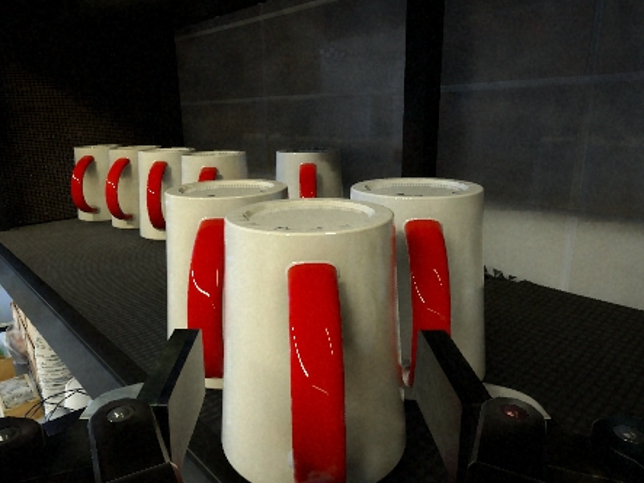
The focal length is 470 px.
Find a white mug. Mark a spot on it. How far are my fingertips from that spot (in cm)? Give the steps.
Where the fingertips would meet: pixel (310, 350), depth: about 14.4 cm
White mug: pixel (284, 265), depth: about 17.4 cm
Forward = object depth - fingertip depth = 17.4 - 14.4 = 3.0 cm
Right of the fingertips: about -0.9 cm
Down from the fingertips: about -2.4 cm
Total distance = sqrt(forward^2 + right^2 + down^2) = sqrt(3.0^2 + (-0.9)^2 + (-2.4)^2) = 3.9 cm
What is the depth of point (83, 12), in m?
0.671
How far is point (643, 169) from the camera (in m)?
0.346
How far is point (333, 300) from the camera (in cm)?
15.9
